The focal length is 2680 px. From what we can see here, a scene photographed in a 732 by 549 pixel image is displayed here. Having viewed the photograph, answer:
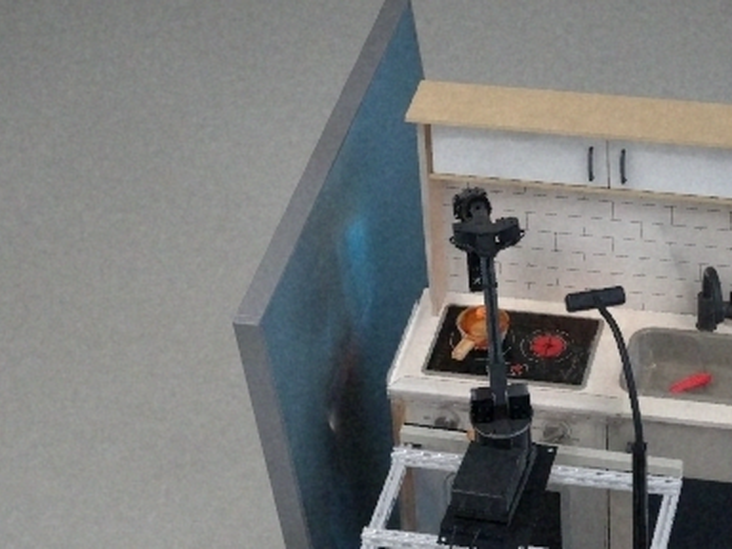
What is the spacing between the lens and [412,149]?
5.098 m

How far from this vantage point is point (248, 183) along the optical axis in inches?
241.09

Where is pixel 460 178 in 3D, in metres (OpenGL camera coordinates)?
(0.157, 0.160, -4.441)

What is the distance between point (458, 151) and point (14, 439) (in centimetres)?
145.0

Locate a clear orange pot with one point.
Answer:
(471, 342)

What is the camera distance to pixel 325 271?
4594 millimetres

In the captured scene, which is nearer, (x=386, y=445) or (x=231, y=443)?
(x=386, y=445)

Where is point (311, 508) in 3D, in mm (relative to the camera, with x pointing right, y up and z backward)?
(-92, -396, -4546)

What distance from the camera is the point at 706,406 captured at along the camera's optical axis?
14.339ft

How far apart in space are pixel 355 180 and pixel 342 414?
41.7 cm

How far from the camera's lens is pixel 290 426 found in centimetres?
443.3

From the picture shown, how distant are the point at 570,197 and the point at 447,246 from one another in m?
0.254

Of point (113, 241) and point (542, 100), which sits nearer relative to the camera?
point (542, 100)

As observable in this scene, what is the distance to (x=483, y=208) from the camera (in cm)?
422.9

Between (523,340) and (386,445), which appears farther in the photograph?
(386,445)

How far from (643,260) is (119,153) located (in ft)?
6.708

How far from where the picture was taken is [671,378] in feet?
14.868

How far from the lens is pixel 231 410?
5.466 m
